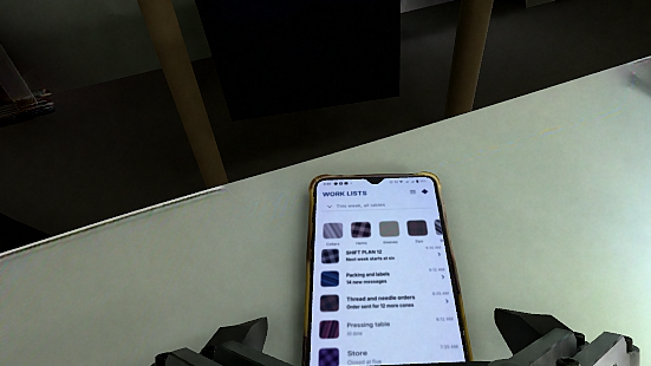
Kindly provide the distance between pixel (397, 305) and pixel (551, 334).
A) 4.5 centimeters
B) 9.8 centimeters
B) 9.8 centimeters
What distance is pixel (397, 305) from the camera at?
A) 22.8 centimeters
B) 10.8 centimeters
A) 22.8 centimeters
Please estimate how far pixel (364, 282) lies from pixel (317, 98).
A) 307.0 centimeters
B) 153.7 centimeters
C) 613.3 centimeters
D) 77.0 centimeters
D) 77.0 centimeters
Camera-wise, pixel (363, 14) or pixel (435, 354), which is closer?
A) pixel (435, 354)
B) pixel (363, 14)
A) pixel (435, 354)
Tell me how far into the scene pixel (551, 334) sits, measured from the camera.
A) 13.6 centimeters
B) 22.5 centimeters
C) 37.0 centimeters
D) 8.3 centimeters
A) 13.6 centimeters
